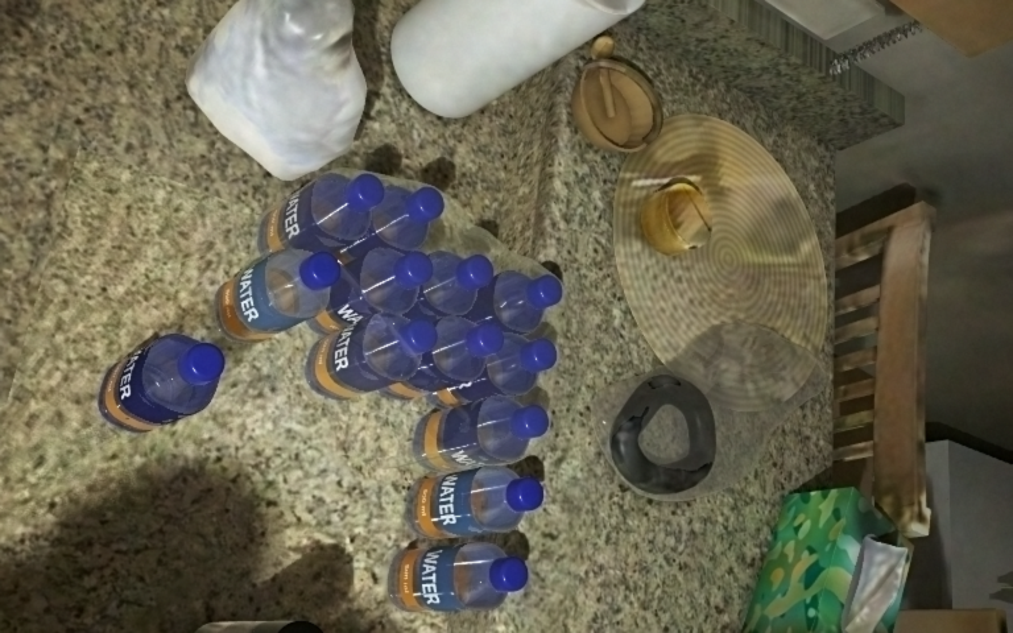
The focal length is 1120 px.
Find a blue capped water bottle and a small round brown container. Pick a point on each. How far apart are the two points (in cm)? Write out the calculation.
Blue capped water bottle: pixel (412, 591), depth: about 106.4 cm
Small round brown container: pixel (636, 116), depth: about 129.0 cm
Difference in the image plane: about 54.9 cm
Depth difference = 129.0 - 106.4 = 22.6 cm
Straight-line distance = sqrt(difference in the image plane^2 + depth difference^2) = sqrt(54.9^2 + 22.6^2) = 59.4 cm
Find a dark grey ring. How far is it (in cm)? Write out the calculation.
Pixel: (648, 435)
Edges: (680, 352), (749, 472)
Size in pixels = sqrt((749 - 680)^2 + (472 - 352)^2) = 138 px
Physical size: about 15.7 cm
Depth = focal length * physical size / size in pixels = 1120 * 15.7 / 138 = 127.4 cm
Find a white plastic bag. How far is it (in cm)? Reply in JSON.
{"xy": [273, 50], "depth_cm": 94.0}
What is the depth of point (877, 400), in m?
1.355
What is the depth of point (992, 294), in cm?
203.5
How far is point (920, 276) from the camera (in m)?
1.389
